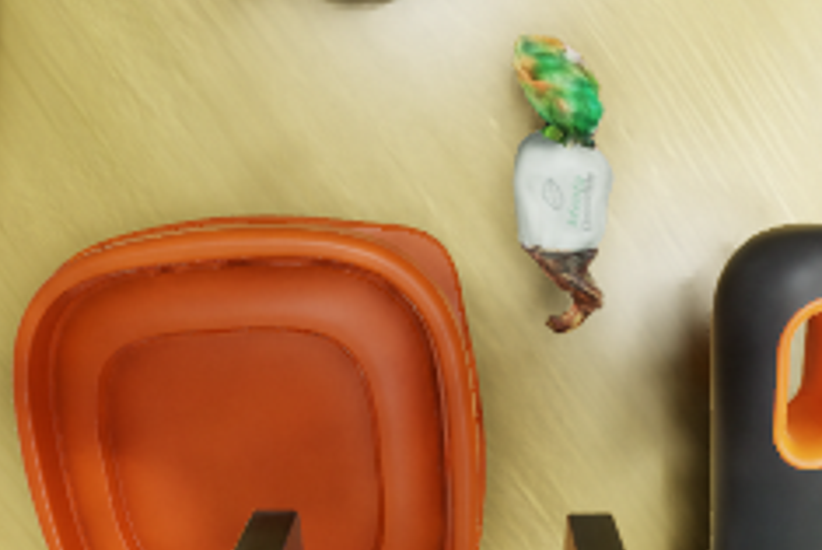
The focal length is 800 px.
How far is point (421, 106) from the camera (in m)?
0.17
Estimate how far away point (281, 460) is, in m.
0.18
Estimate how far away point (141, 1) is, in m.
0.16
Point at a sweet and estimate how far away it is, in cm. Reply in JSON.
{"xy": [550, 68], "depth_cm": 15.3}
